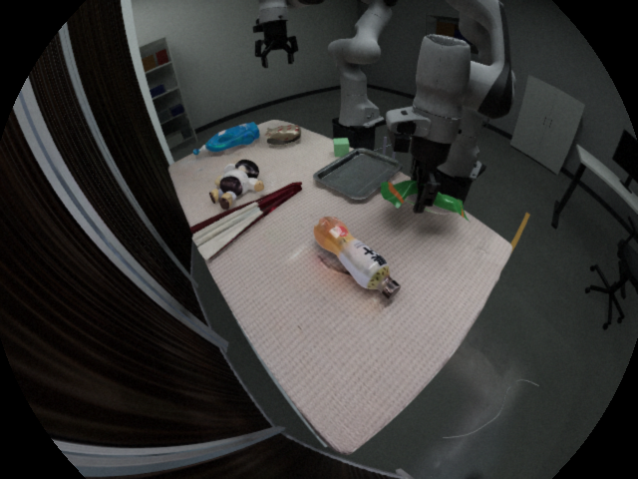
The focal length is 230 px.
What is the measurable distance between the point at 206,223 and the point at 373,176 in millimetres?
489

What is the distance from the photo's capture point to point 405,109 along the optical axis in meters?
0.340

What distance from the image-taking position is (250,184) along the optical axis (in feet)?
2.077

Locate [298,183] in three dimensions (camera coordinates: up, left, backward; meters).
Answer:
(0.152, 0.055, -0.609)

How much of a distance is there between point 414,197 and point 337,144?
38.1 cm

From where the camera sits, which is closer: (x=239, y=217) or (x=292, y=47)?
(x=239, y=217)

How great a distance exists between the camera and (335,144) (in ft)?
2.337

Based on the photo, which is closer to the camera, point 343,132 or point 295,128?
point 295,128

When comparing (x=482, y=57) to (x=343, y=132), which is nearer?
(x=482, y=57)

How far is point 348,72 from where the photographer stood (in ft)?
2.470

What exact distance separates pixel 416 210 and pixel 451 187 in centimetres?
31.6

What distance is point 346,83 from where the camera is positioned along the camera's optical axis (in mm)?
778

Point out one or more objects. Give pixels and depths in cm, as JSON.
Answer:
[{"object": "drink bottle", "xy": [367, 269], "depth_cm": 37.6}, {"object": "plush doll", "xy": [231, 183], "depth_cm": 59.7}, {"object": "beige pouch", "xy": [284, 131], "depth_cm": 81.8}, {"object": "metal tray", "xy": [363, 171], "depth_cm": 67.7}, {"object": "blue pump bottle", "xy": [244, 133], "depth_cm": 84.1}]

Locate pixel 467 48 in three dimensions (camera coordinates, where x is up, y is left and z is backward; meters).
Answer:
(0.273, -0.212, -0.198)

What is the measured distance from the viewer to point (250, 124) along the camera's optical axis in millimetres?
881

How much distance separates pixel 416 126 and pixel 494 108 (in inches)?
6.24

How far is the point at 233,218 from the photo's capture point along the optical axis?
539 millimetres

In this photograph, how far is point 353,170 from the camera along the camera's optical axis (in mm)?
683
